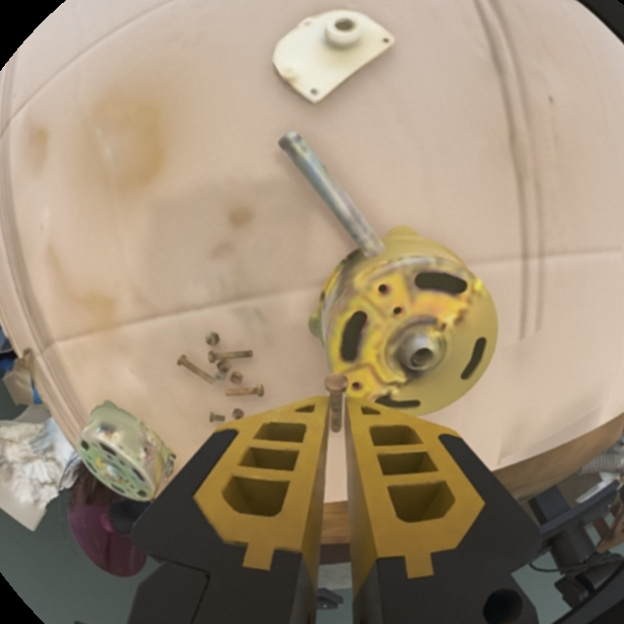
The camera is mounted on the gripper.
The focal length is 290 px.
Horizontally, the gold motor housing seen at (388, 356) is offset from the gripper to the right.
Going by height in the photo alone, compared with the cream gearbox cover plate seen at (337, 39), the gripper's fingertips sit lower.
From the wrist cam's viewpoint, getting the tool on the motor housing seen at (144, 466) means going down.
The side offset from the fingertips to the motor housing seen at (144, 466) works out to 133 millimeters to the left.
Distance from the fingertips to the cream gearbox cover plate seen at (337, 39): 147 millimeters.
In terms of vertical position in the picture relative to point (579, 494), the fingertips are further up.
